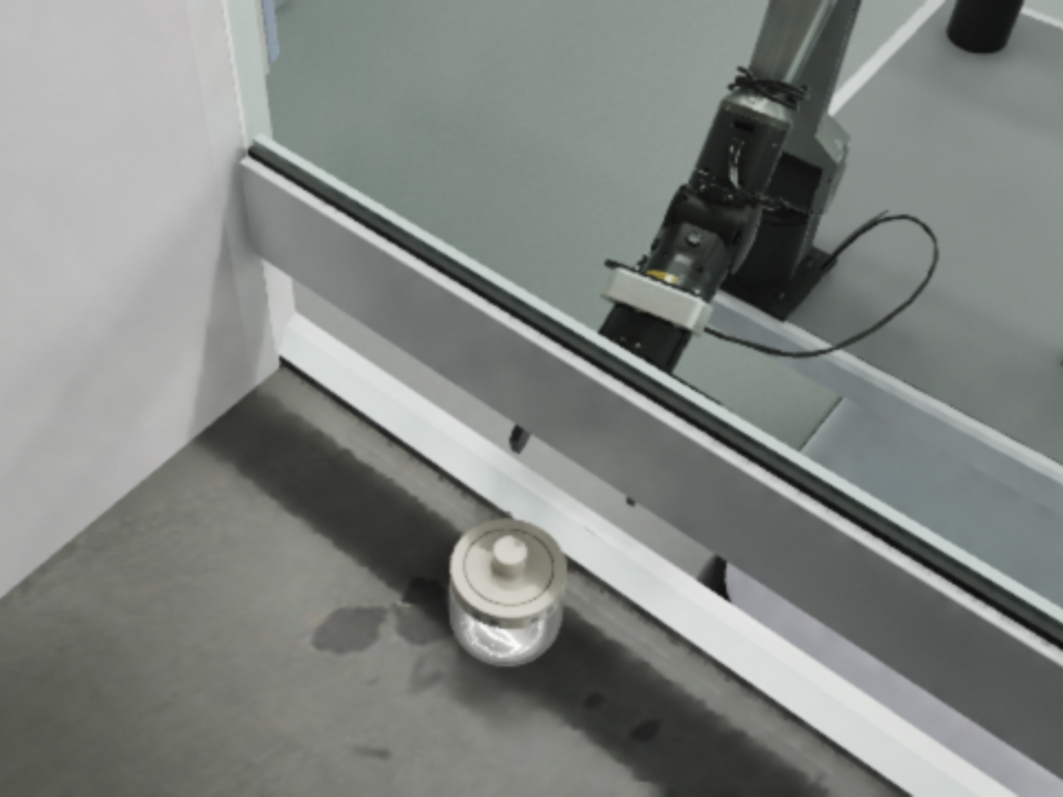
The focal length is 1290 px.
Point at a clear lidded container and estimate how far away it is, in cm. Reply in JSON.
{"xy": [508, 625], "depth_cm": 85.9}
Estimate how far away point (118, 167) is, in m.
0.827
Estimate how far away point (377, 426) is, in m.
1.049
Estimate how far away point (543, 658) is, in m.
0.922
